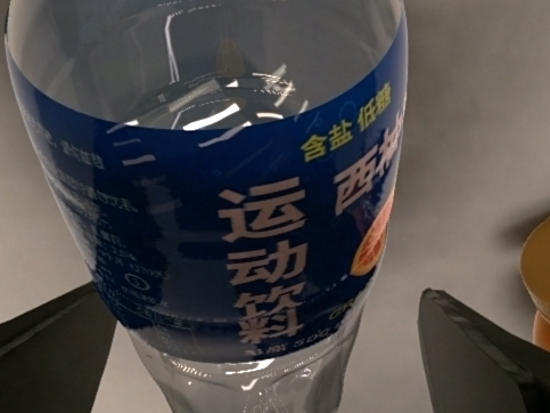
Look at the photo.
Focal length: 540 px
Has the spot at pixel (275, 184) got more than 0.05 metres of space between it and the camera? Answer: Yep
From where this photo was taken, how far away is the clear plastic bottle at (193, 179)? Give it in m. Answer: 0.069
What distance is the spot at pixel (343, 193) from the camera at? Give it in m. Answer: 0.079
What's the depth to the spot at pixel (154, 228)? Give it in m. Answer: 0.076
